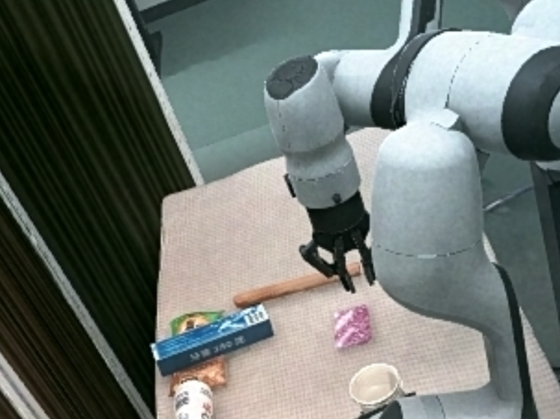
Which has the lower depth value, the paper cup at (370, 381) or the magenta cards at (357, 327)?
The paper cup is the nearer one.

For the spot at (91, 89) and the spot at (329, 266), whose distance to the camera is larger?
The spot at (91, 89) lies farther out.

camera to the brown wooden rod at (300, 285) distance pls
I need it in cm.
The camera is 159 centimeters from the brown wooden rod at (300, 285).

How far does the camera sit from the blue long box at (207, 340) in cm?
Depth: 149 centimeters.

